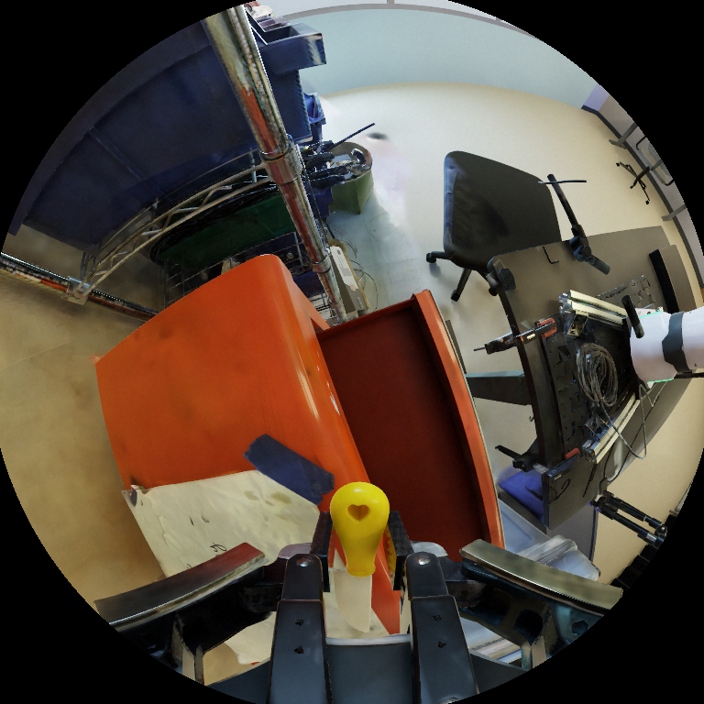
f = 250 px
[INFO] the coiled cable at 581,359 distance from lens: 33.5 cm
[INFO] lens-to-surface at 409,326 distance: 33.0 cm
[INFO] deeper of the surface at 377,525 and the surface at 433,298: the surface at 433,298
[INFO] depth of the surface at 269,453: 15.2 cm
